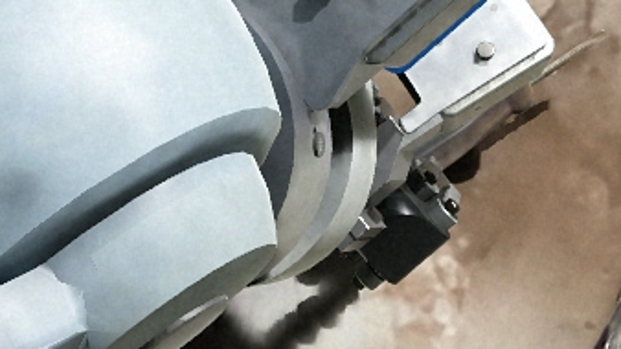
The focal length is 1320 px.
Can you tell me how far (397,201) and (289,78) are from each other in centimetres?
12.4

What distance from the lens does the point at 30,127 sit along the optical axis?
20.9cm

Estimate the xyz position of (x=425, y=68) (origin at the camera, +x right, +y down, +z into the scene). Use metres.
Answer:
(0.034, -0.031, 0.385)

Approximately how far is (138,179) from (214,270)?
22 mm

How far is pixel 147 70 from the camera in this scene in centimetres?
21.8

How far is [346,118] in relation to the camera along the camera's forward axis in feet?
1.081

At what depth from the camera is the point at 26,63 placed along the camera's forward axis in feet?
0.690

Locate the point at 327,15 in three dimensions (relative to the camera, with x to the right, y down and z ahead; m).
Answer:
(0.004, -0.036, 0.297)

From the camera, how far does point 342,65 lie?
296 mm

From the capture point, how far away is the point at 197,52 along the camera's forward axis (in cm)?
22.6

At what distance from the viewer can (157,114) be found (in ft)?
0.713

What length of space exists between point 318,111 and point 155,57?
0.084 metres

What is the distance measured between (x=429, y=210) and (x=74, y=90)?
0.223 meters

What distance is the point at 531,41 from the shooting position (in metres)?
0.386

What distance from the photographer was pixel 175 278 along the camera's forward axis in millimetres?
223

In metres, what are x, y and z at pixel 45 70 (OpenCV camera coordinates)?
(-0.042, -0.016, 0.211)
